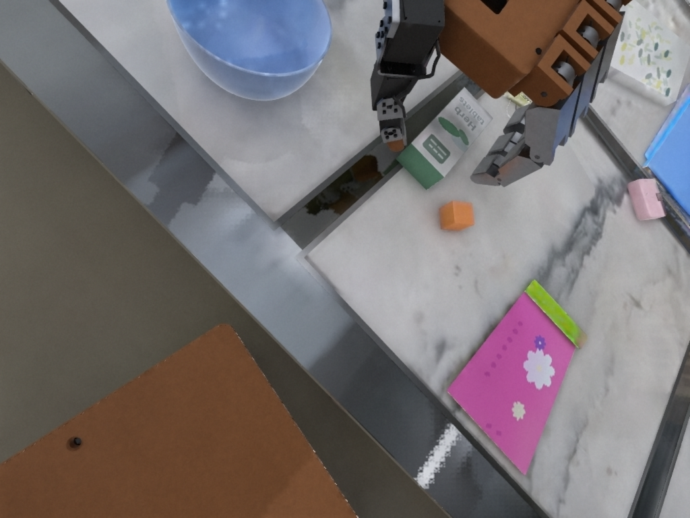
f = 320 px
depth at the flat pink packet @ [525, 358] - 40.5 cm.
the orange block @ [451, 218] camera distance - 38.8 cm.
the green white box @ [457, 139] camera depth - 39.5 cm.
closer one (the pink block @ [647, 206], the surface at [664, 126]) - The pink block @ [647, 206].
